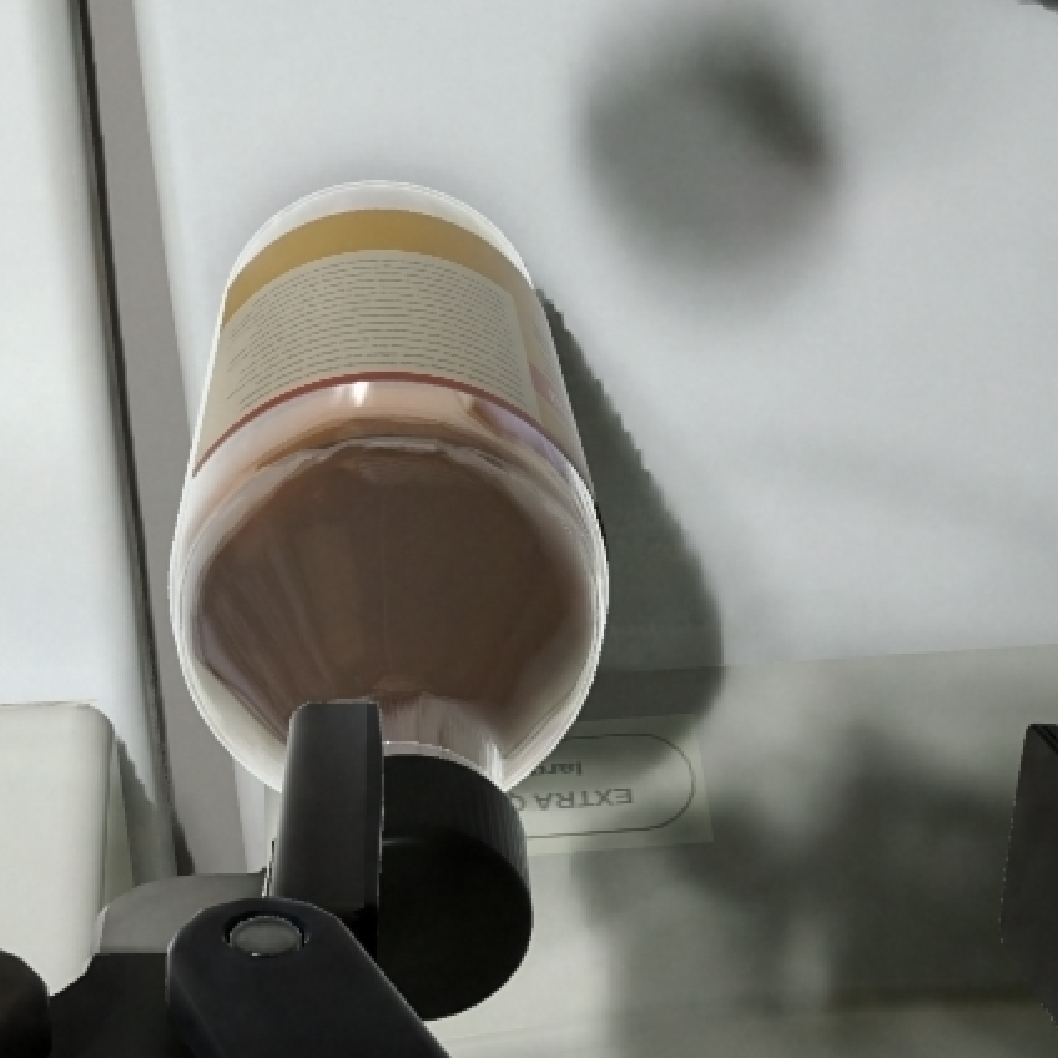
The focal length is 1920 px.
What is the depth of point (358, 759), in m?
0.15
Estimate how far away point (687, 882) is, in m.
0.40
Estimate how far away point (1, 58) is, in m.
0.35
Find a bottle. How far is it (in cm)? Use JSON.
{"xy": [310, 527], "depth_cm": 25.8}
